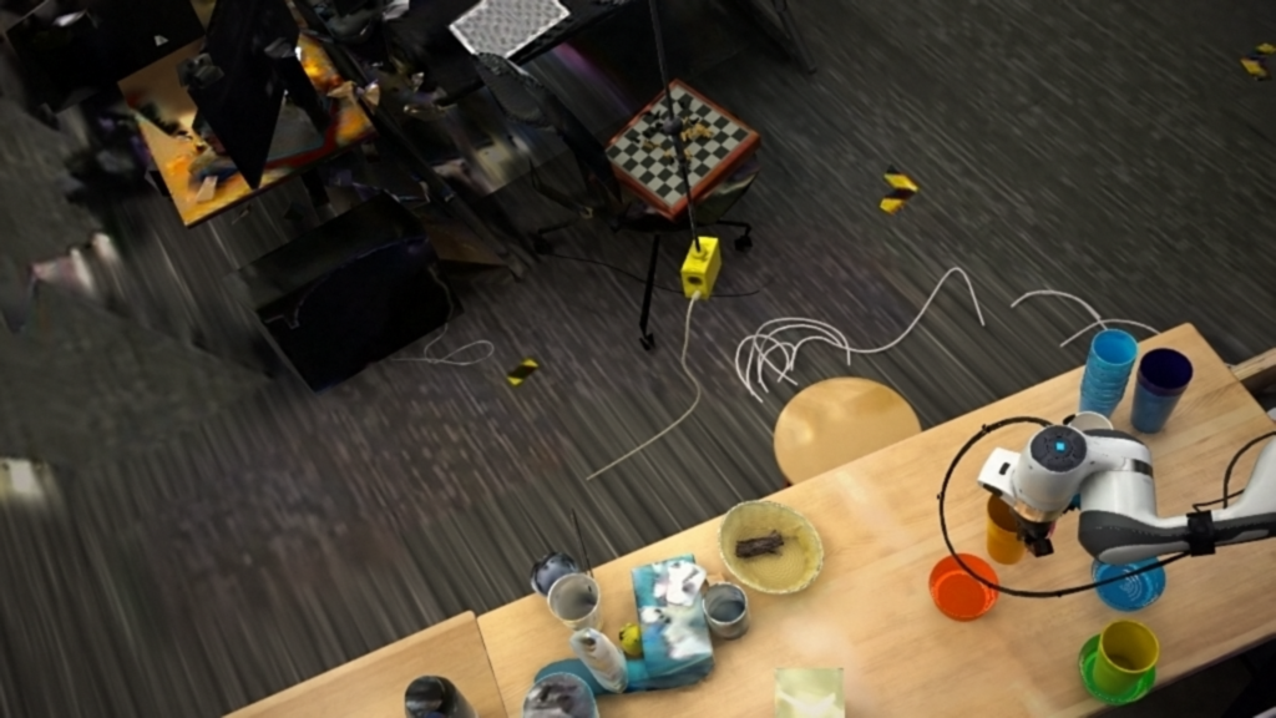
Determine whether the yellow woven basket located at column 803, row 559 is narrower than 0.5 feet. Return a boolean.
False
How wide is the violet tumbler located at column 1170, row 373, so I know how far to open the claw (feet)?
0.3
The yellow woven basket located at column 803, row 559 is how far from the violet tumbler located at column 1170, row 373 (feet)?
2.5
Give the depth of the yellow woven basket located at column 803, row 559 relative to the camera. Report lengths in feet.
7.1
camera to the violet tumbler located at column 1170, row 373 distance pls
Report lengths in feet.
7.0
